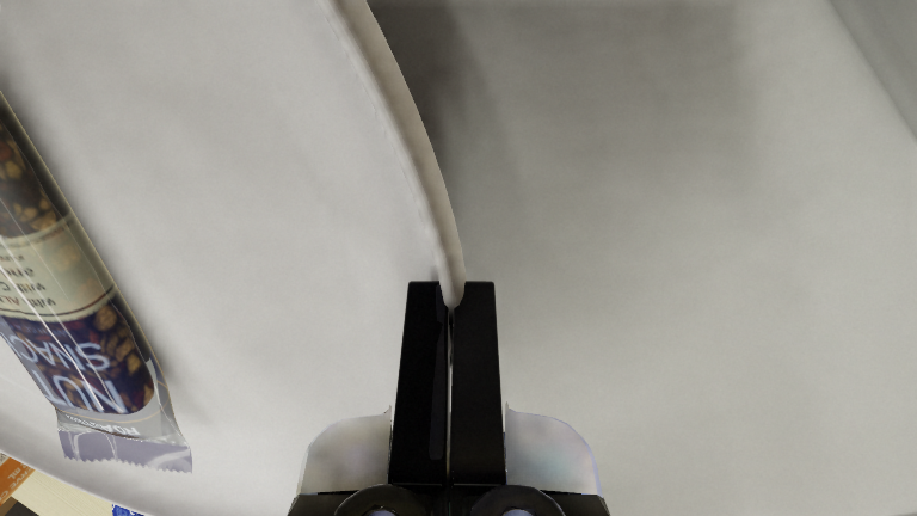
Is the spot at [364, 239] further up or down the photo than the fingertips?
Up

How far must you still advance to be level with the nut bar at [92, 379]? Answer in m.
Around 0.018 metres

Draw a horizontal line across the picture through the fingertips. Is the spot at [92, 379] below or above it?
Below

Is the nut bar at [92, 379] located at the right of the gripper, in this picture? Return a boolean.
False

